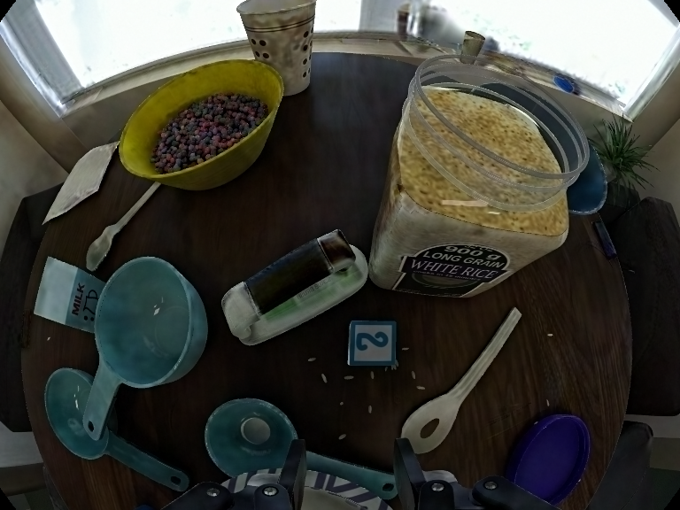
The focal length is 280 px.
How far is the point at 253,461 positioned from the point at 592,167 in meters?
0.422

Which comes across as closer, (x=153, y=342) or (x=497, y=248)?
(x=497, y=248)

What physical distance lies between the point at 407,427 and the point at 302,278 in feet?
0.442

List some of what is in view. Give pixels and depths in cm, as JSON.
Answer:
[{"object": "teal measuring cup", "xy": [65, 390], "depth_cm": 15.5}, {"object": "light blue box", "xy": [74, 307], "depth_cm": 16.4}, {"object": "clear jar", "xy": [444, 177], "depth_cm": 10.9}, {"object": "wooden letter block", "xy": [377, 349], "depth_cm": 17.4}]

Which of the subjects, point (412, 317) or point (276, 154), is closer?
point (412, 317)

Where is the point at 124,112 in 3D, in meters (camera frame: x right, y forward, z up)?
(-0.848, 0.790, 0.563)

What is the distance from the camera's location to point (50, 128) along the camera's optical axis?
2.375ft

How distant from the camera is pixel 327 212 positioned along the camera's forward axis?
0.249 m

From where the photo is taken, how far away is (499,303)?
21.7cm

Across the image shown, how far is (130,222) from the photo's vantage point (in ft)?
0.809

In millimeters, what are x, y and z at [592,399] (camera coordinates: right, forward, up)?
(252, 176, -144)

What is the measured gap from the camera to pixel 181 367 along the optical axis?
5.96 inches

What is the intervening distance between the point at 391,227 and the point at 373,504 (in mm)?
172

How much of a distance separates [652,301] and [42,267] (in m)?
1.687

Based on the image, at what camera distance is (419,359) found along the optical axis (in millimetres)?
201

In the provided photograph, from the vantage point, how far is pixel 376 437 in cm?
17.9

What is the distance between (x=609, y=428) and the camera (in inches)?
6.32

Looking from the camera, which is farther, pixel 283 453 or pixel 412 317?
pixel 412 317
